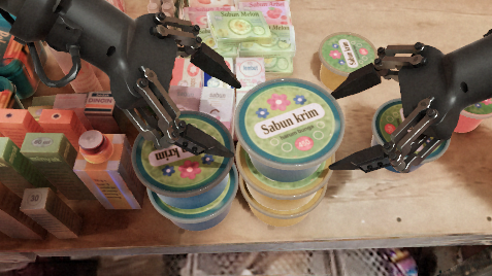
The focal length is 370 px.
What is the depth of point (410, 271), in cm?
113.2
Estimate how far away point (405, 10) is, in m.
0.758
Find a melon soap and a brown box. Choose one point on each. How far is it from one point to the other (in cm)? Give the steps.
Melon soap: pixel (228, 30), depth ≈ 59.7 cm
Brown box: pixel (58, 214), depth ≈ 44.1 cm
Offset across the image ≈ 33.7 cm
Depth offset = 59.7 - 44.1 = 15.6 cm
Straight-line distance = √(offset across the image² + depth offset²) = √(33.7² + 15.6²) = 37.1 cm
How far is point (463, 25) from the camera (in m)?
0.748
